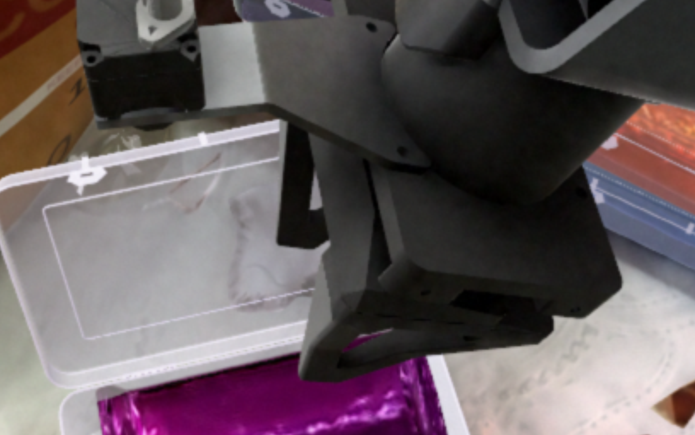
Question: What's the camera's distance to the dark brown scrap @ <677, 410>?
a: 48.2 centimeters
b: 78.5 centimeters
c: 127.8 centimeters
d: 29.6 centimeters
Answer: a

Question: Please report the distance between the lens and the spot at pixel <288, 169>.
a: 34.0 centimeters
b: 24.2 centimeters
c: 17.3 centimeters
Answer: a

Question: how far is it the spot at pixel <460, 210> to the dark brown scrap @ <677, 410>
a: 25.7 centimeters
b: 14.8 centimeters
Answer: a

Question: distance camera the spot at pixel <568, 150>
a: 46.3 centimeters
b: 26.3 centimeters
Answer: b

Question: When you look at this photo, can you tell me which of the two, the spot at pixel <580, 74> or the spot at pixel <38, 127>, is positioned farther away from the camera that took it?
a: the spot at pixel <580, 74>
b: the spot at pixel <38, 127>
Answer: b

